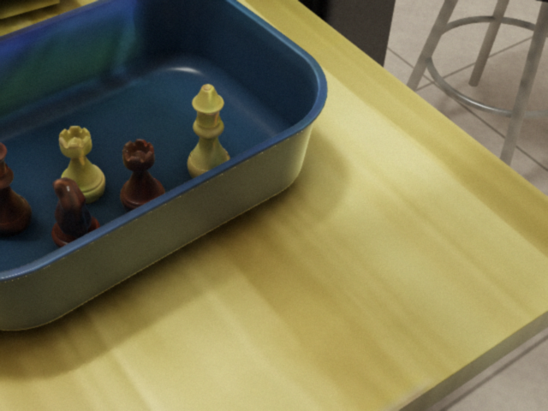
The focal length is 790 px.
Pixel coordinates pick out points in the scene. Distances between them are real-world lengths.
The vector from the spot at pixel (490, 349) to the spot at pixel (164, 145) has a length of 8.8 in.
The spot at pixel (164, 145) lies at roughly 19.1 in from the camera.
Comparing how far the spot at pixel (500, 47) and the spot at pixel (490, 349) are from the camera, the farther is the spot at pixel (500, 47).
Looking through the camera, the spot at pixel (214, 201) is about 16.4 in away.
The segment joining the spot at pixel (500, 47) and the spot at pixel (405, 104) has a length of 56.7 in.
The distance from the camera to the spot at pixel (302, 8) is 23.6 in.
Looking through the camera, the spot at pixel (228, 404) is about 14.6 in away.
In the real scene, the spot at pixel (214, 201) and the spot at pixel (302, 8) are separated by 9.5 in, point to point.
